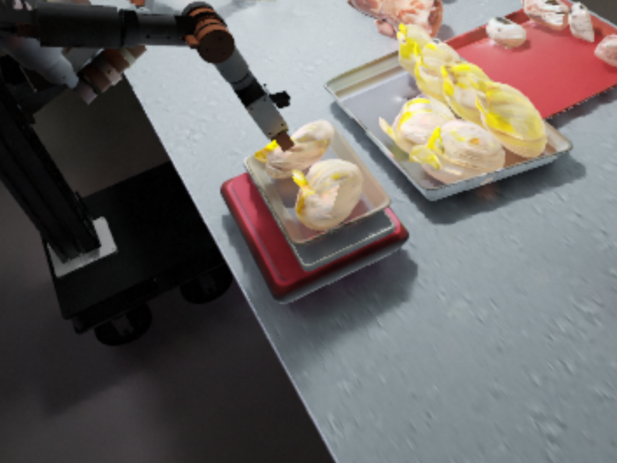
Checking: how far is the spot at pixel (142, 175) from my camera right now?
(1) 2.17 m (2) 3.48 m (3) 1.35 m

1

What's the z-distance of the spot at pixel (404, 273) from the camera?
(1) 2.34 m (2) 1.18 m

2

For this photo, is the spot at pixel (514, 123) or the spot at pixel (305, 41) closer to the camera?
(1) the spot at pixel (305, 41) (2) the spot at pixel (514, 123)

2

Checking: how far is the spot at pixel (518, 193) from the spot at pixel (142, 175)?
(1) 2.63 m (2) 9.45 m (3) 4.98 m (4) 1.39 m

4

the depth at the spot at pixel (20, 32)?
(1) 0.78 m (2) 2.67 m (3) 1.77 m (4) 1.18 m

1

